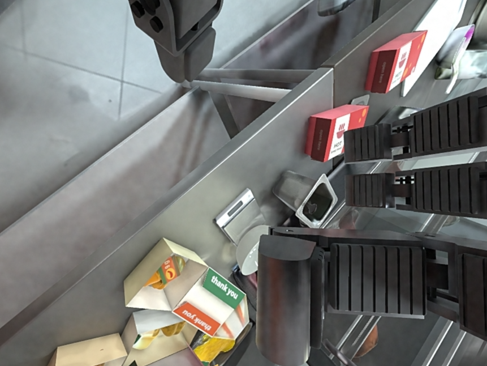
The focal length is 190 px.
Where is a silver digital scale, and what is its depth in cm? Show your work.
Position in the image: (230, 221)
Edge pixels: (224, 233), (257, 203)
Span in the image = sqrt((257 - 224)**2 + (233 - 203)**2) = 45 px
Actual span ~ 10.3 cm
Distance = focal length * actual span / span in the image = 190 * 10.3 / 45 = 43.5 cm
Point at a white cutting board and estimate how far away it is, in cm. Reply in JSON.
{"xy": [443, 26], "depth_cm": 71.2}
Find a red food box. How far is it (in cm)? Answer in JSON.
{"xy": [405, 46], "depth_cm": 49.9}
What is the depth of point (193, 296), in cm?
39.6
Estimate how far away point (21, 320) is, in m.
0.291
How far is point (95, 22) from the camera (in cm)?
73.9
